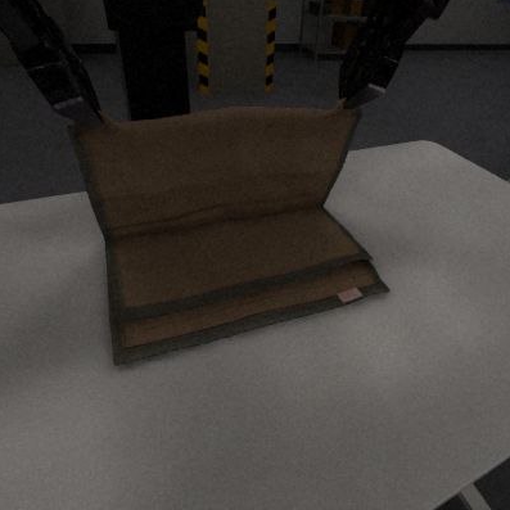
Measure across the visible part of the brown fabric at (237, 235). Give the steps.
True size: about 25.1 cm
Endpoints: (213, 110), (256, 328)
Size in the image = sqrt((256 - 213)^2 + (328 - 110)^2) = 222 px
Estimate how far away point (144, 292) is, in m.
0.467
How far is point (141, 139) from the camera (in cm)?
42.2
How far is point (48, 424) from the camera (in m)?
0.342
